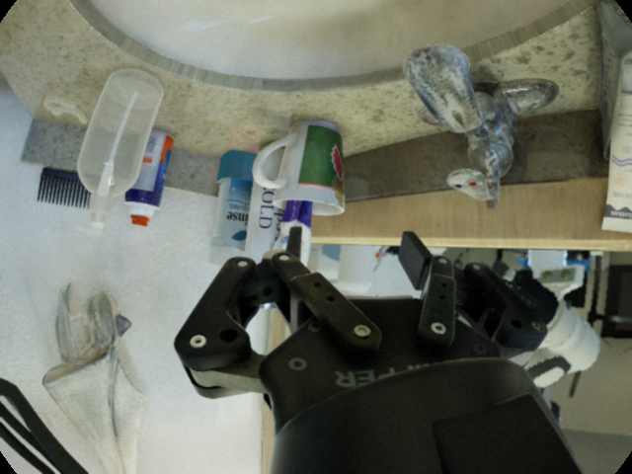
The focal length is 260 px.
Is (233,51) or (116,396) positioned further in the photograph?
(116,396)

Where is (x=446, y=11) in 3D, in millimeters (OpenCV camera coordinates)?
(133, -229, 173)

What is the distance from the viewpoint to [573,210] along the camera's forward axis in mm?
162

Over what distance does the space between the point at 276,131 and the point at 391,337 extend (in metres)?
0.34

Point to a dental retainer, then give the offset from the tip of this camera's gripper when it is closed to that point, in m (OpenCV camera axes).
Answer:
(57, 101), offset (-0.375, -0.186, 0.025)

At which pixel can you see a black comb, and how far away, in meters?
(50,173), 0.274 meters

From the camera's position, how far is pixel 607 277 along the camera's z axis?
5.31 inches

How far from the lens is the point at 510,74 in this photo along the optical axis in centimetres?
15.5

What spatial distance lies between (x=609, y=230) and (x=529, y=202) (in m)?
0.09

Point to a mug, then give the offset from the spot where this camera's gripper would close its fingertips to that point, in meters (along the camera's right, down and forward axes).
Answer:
(305,154), offset (-0.035, -0.098, 0.125)

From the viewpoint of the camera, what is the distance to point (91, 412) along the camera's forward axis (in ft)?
0.81

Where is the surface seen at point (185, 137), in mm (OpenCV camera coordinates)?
(-216, -164, 377)

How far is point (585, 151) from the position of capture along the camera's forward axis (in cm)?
15.1

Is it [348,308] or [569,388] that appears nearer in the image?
[348,308]

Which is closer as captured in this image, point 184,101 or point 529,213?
point 529,213

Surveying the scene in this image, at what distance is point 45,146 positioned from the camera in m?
0.26

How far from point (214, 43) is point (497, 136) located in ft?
1.01

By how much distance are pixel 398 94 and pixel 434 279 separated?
21.3 cm

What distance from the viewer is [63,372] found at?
0.764 ft

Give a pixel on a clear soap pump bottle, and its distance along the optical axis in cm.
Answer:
(113,152), 18.6 cm

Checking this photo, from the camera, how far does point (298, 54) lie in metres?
0.25
